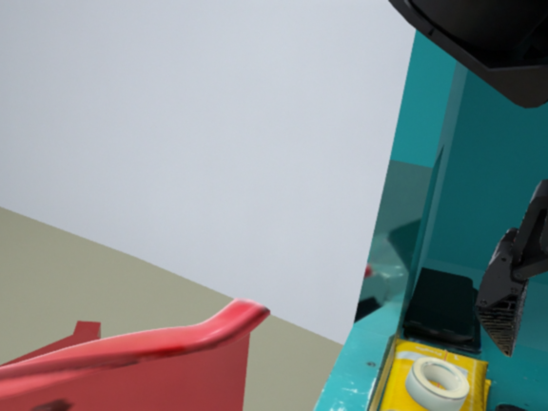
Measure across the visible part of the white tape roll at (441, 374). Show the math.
Real span ≈ 4.8 cm
Edges: (409, 372), (465, 399)
Span in pixels = √((465 − 409)² + (399 − 372)²) = 62 px
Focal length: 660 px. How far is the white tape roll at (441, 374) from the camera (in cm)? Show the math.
Depth = focal length × real span / span in pixels = 660 × 4.8 / 62 = 51.1 cm
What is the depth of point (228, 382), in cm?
72.7
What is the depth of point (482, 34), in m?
0.30
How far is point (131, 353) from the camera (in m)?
0.54
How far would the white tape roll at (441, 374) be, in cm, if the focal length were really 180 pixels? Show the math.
Depth = focal length × real span / span in pixels = 180 × 4.8 / 62 = 13.9 cm
